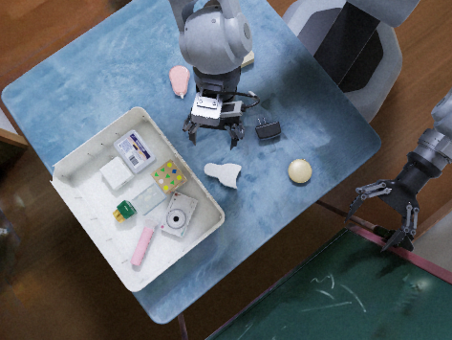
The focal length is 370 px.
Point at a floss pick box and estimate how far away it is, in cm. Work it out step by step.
Location: (139, 153)
Opposite edges: (123, 135), (147, 168)
Span in pixels = √((147 - 123)² + (168 - 135)²) = 41 px
Real span ≈ 9.4 cm
Distance from the camera = focal length · real span / span in pixels = 370 · 9.4 / 41 = 84.8 cm
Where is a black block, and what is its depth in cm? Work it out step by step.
Location: (275, 129)
Opposite edges: (254, 131), (279, 125)
Span in pixels = √((279 - 254)² + (131 - 125)²) = 26 px
Real span ≈ 6.3 cm
Distance from the camera = focal length · real span / span in pixels = 370 · 6.3 / 26 = 89.7 cm
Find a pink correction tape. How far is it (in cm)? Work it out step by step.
Location: (180, 77)
Opposite edges: (179, 65), (179, 95)
Span in pixels = 95 - 65 = 30 px
Real span ≈ 7.6 cm
Distance from the camera = focal length · real span / span in pixels = 370 · 7.6 / 30 = 93.7 cm
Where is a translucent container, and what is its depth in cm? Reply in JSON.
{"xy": [155, 195], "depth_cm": 85.0}
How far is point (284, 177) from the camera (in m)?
0.899
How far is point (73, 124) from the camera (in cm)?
90.3
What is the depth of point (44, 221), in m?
1.528
